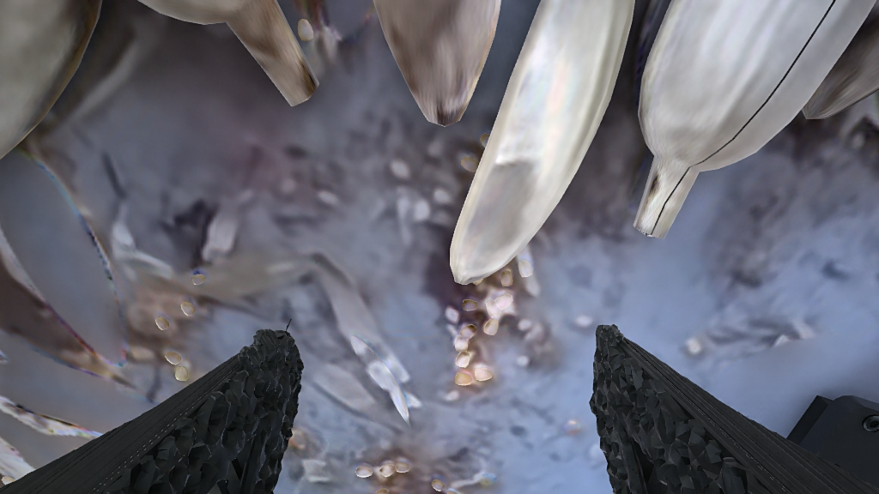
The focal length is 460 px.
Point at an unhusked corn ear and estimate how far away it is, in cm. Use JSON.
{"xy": [572, 92], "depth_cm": 17.8}
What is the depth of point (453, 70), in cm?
18.3
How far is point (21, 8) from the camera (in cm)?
17.6
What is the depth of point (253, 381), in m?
0.082
